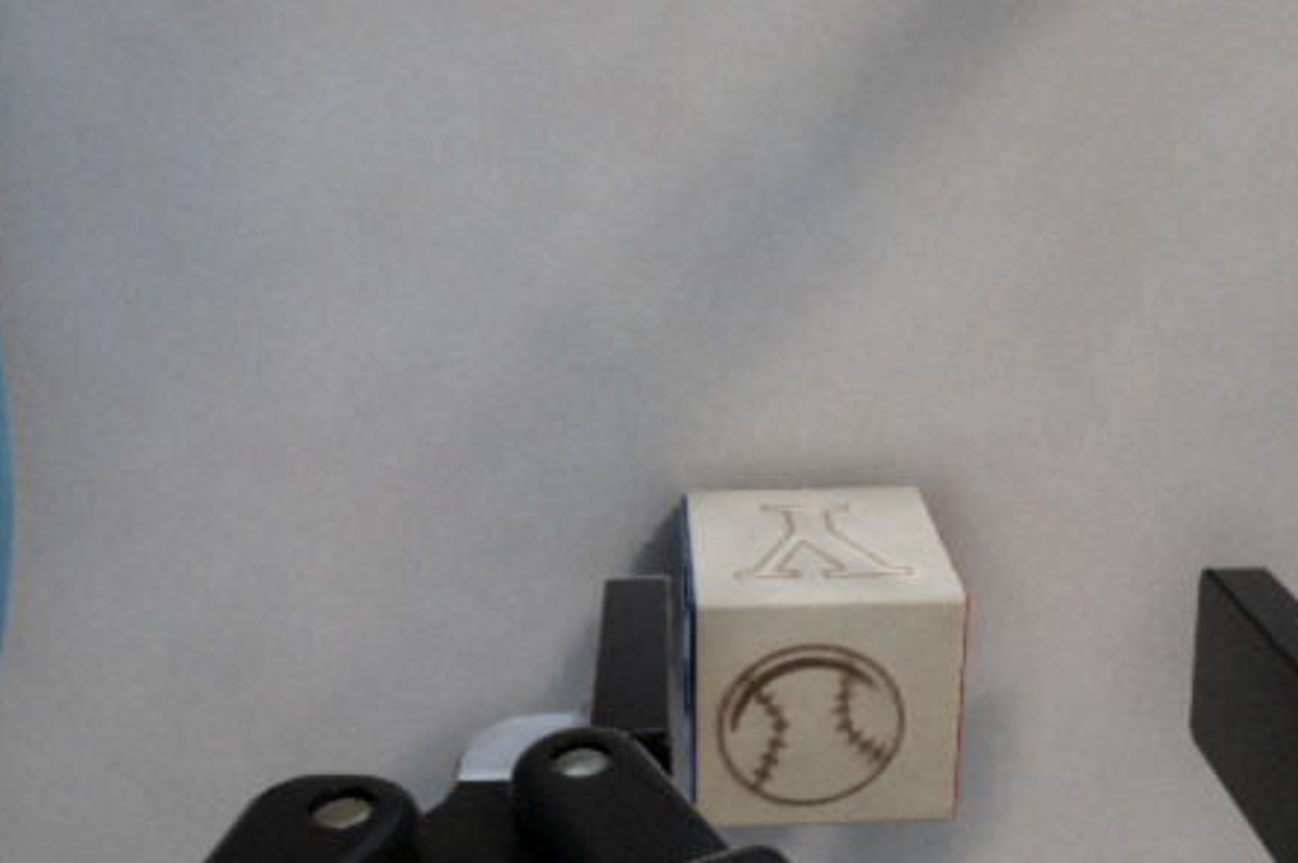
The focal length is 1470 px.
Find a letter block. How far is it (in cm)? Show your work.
Location: (853, 579)
Edge pixels: (825, 490), (825, 824)
Apparent size = 824 - 490 = 334 px
True size ≈ 4.0 cm
Distance = focal length * true size / apparent size = 1470 * 4.0 / 334 = 17.6 cm
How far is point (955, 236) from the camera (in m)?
0.181
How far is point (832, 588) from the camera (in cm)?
16.3
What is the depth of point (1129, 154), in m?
0.178
